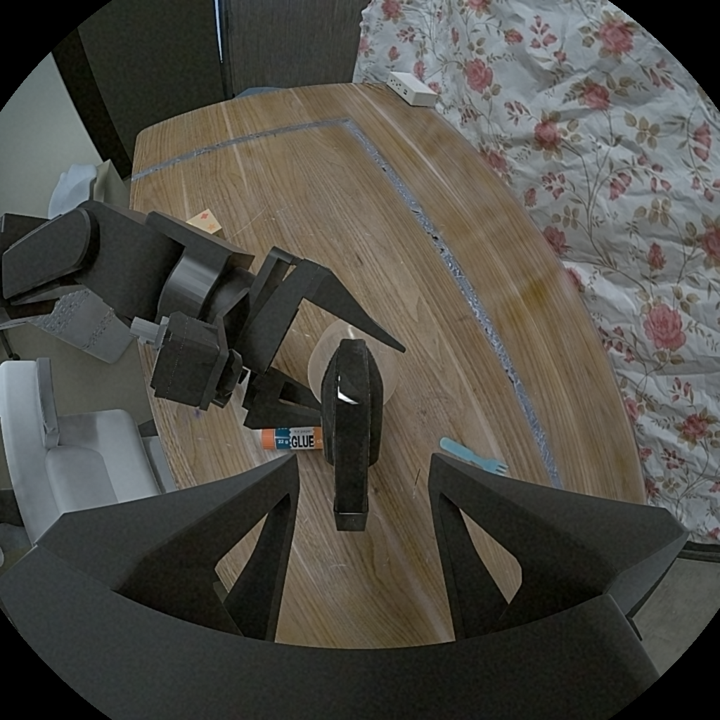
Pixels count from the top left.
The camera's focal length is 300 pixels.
Prompt: Tell me the distance between the camera and the point at <474, 140>. (in mm)
Response: The distance between the lens and the point at <474, 140> is 538 millimeters.

Prompt: For this image, determine the depth of the blue toy fork at <444, 443>. (in mm)
Response: The photo places the blue toy fork at <444, 443> at a depth of 355 millimeters.

Prompt: Range to the white power strip box at <405, 88> (mm)?
Response: The photo places the white power strip box at <405, 88> at a depth of 537 millimeters.

Prompt: How much farther than the point at <354, 316> is the point at <439, 602> from the camera (mm)?
Response: From the viewpoint, the point at <439, 602> is farther than the point at <354, 316> by approximately 131 millimeters.

Prompt: Depth of the point at <467, 75> from the viewer (mm)?
Response: Seen from the camera, the point at <467, 75> lies at a depth of 403 millimeters.

